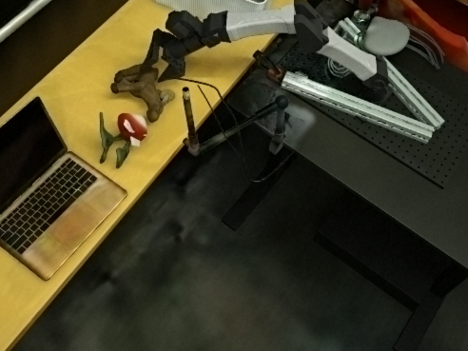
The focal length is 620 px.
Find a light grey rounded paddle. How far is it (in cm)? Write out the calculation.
Location: (379, 39)
Edges: (358, 32), (406, 42)
Size in pixels = sqrt((406 - 358)^2 + (42 - 32)^2) = 49 px
True size ≈ 15.0 cm
Distance = focal length * true size / size in pixels = 620 * 15.0 / 49 = 189.8 cm
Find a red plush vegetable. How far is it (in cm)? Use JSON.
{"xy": [135, 122], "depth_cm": 169.5}
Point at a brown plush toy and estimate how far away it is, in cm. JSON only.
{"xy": [146, 93], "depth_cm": 176.4}
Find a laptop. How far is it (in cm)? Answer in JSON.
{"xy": [66, 224], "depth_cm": 158.2}
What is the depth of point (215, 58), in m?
1.94
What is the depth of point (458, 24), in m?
2.53
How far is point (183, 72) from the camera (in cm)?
177.6
